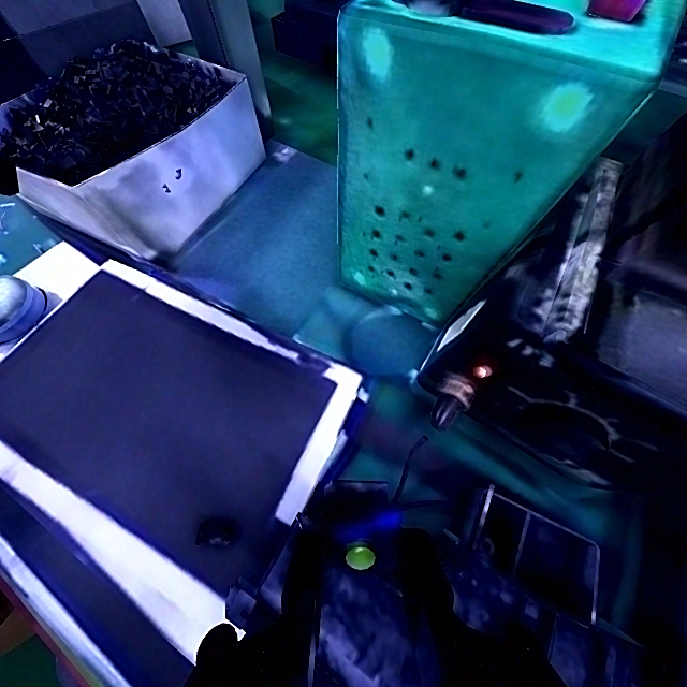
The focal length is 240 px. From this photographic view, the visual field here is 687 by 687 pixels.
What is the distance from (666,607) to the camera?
123 millimetres

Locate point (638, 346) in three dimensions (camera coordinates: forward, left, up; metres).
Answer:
(0.083, -0.103, -0.001)

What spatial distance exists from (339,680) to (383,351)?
162 mm

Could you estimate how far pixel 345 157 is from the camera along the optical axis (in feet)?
0.380

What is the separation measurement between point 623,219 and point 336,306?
163 mm

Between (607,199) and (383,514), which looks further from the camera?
(607,199)

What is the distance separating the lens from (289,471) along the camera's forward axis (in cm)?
14.3

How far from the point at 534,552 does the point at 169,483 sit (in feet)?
0.689

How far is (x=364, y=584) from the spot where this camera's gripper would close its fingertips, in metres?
0.056

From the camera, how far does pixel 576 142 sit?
0.246 feet

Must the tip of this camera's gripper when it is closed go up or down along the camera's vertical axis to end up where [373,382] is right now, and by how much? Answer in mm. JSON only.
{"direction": "up", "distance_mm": 37}

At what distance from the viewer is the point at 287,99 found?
312mm

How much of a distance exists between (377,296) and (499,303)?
10.5 centimetres

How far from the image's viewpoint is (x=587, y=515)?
146 mm

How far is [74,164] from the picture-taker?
0.569 feet

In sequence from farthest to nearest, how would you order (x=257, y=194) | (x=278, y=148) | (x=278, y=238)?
1. (x=278, y=148)
2. (x=257, y=194)
3. (x=278, y=238)

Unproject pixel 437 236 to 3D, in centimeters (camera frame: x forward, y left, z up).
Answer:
(12.6, -5.0, 5.7)

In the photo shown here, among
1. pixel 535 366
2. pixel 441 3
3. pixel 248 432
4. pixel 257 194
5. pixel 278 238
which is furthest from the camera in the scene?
pixel 257 194

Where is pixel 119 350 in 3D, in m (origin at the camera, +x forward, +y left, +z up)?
(0.170, 0.161, -0.005)

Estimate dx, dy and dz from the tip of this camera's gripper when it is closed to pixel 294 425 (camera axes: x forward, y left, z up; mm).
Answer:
(75, 37, 13)

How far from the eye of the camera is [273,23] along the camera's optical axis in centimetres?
33.6

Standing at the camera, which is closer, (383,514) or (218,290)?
(383,514)

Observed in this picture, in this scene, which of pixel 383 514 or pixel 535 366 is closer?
pixel 383 514

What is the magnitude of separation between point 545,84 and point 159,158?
22.9cm

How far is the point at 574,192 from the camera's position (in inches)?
4.83

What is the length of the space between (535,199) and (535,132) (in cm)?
2.2

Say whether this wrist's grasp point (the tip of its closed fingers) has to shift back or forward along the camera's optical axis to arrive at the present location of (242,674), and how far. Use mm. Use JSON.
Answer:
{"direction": "back", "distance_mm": 33}
